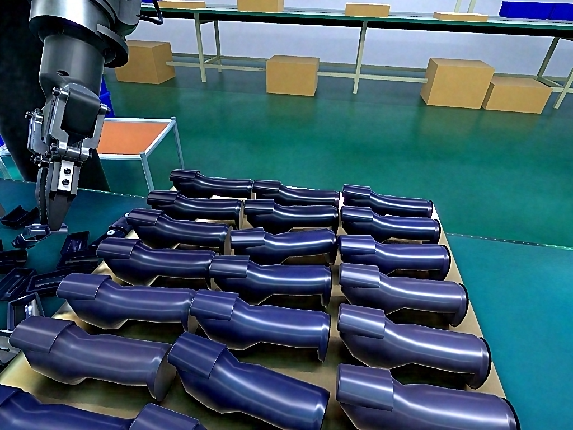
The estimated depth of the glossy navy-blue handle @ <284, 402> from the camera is 6.4 inches.
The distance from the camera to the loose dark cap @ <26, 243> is 10.3 inches.
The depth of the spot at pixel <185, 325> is 8.3 inches.
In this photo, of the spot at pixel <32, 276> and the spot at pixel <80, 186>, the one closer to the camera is the spot at pixel <32, 276>.
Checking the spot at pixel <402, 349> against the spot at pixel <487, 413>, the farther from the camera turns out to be the spot at pixel <402, 349>.
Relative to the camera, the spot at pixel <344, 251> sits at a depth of 10.0 inches.
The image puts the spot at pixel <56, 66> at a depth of 11.1 inches.
